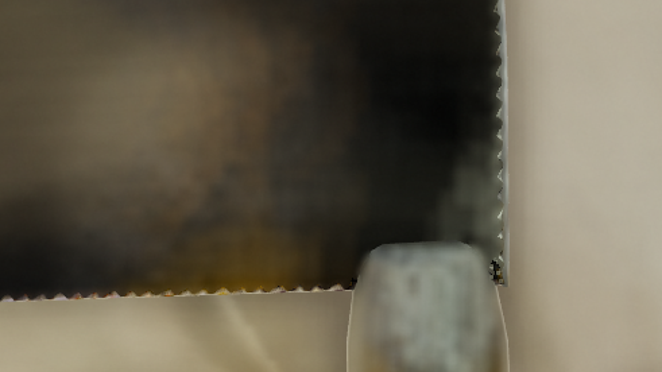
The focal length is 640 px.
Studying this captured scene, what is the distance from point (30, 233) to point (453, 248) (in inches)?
2.33

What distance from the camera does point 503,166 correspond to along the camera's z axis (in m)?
0.083

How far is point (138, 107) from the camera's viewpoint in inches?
3.49

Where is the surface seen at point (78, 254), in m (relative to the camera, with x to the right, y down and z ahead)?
(-0.035, 0.010, 0.092)

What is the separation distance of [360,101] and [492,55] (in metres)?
0.018

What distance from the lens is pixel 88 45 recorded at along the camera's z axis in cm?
8.9

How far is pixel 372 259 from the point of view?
8.6 cm

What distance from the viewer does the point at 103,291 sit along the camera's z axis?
9.2 cm

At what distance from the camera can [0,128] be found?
0.092 meters

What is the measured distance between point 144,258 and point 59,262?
12mm

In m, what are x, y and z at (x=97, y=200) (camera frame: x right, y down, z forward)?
(-0.032, 0.002, 0.090)

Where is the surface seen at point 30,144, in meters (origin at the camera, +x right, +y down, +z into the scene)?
(-0.042, -0.006, 0.091)

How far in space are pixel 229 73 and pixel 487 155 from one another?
3.6 cm

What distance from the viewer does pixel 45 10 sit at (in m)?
0.089

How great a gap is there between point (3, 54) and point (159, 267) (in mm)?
36

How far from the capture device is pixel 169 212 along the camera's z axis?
8.9 centimetres

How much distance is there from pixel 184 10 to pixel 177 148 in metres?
0.018

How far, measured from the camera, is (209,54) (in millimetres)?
87
